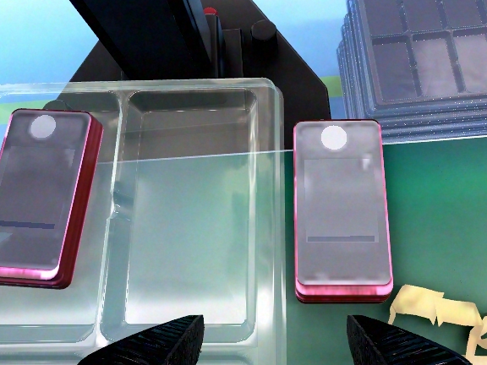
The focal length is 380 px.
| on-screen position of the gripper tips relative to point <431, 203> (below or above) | below |
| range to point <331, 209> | 214 millimetres |
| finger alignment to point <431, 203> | right by 95 millimetres and up by 37 millimetres |
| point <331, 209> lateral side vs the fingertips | right |
